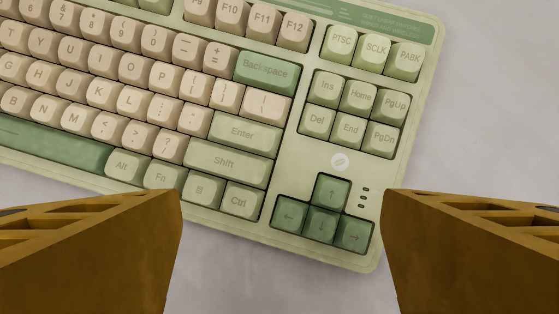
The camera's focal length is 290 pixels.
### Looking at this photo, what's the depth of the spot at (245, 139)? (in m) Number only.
0.167

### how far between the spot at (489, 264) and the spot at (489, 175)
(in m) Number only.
0.185

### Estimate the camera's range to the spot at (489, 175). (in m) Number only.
0.192

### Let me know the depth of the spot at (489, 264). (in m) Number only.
0.041

